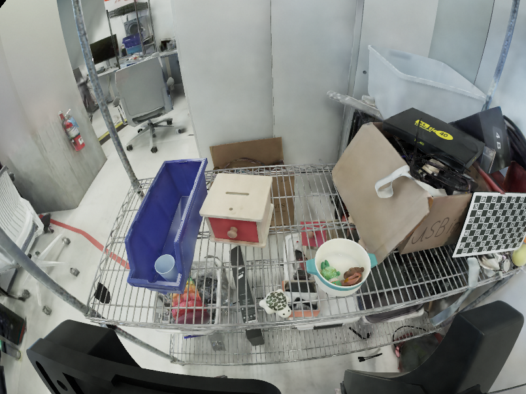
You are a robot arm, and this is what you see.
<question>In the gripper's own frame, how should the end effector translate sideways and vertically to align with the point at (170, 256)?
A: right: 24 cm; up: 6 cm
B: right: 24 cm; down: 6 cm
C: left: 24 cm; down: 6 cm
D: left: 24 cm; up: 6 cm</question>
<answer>C: left: 24 cm; down: 6 cm</answer>
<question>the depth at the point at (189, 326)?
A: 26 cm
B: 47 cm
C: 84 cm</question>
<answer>B: 47 cm</answer>
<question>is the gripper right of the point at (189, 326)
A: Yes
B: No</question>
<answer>A: Yes</answer>
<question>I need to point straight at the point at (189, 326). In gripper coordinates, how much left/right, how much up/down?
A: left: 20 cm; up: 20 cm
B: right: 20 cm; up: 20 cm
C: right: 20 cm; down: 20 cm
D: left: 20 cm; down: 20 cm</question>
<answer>D: left: 20 cm; down: 20 cm</answer>
